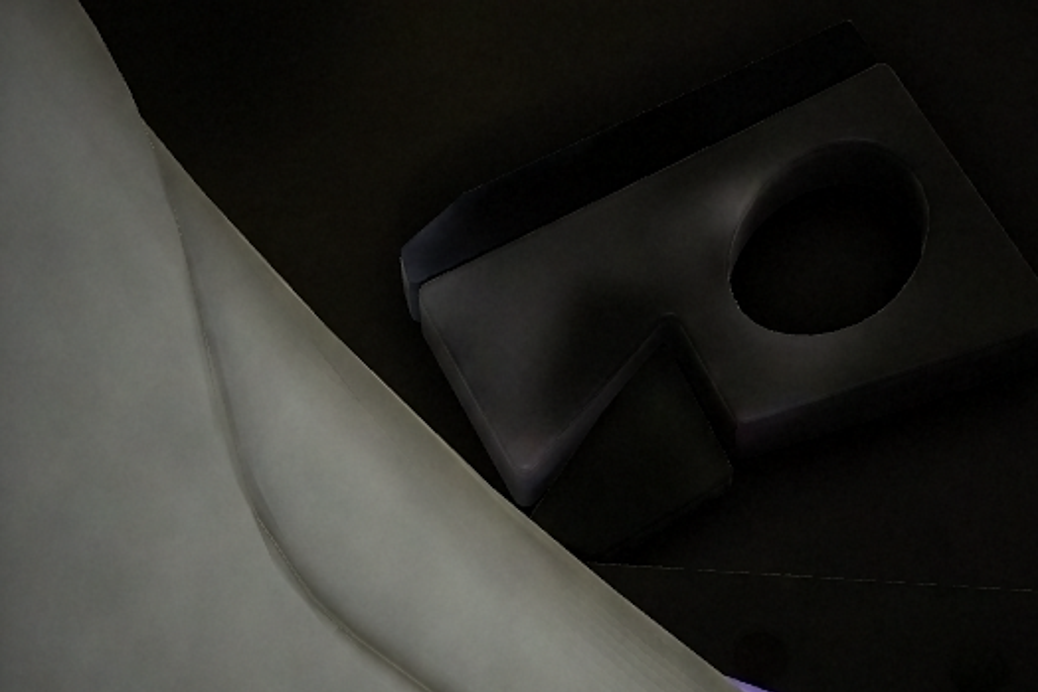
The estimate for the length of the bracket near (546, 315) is 6.7 cm.
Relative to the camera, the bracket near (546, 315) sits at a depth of 55.6 cm.
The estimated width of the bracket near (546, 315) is 4.4 cm.
